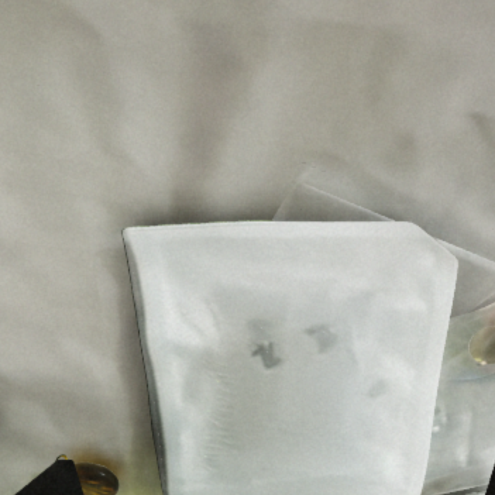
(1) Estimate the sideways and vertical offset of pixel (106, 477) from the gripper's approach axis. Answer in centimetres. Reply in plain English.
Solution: Move the gripper 5.3 cm left and 3.4 cm down.
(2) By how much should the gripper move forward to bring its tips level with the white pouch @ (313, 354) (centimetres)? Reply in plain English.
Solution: The white pouch @ (313, 354): 2.4 cm.
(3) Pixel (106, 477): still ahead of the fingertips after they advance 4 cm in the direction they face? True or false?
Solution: False.
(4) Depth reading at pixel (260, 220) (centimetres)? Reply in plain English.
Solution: That's 10.0 cm.
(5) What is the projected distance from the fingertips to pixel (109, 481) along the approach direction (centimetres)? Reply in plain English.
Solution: Something like 2.6 cm.
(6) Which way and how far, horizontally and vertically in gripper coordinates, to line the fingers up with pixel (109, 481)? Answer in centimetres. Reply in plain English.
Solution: To line the gripper up with pixel (109, 481) in its own frame, it should move 5.3 cm left and 3.6 cm down.
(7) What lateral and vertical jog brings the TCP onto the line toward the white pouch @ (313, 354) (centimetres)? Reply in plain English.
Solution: About 0.8 cm right and 1.4 cm up.
